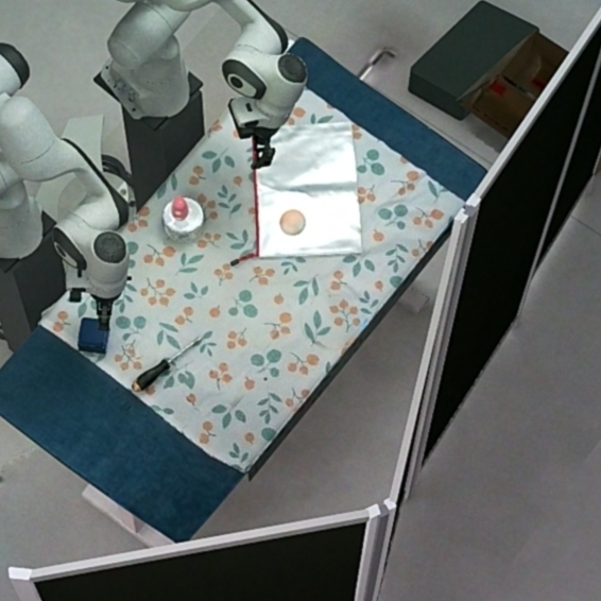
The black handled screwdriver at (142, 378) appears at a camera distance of 4.42 m.
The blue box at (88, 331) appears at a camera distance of 4.43 m.
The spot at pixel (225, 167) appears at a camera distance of 4.66 m.
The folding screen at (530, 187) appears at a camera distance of 4.07 m.
